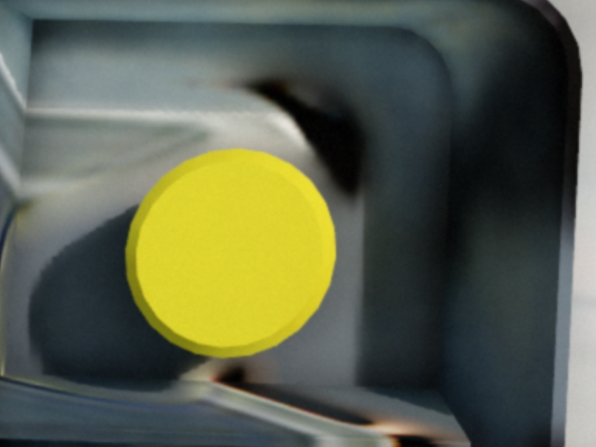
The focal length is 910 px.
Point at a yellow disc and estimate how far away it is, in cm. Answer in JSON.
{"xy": [256, 269], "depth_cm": 13.7}
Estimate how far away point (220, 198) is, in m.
0.138
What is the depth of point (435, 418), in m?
0.146
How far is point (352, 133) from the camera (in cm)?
16.8
